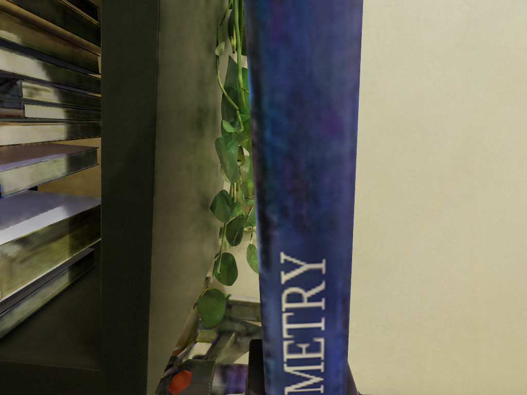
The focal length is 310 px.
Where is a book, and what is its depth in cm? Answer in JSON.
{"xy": [55, 112], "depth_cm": 31.5}
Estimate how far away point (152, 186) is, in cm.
21.9
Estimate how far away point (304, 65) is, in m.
0.07
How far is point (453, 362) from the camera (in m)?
0.70
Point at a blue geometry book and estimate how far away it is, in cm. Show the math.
Position in the image: (299, 269)
Edges: (254, 197), (354, 197)
Apparent size = 354 - 254 = 100 px
True size ≈ 2.8 cm
Depth = focal length · true size / apparent size = 310 · 2.8 / 100 = 8.7 cm
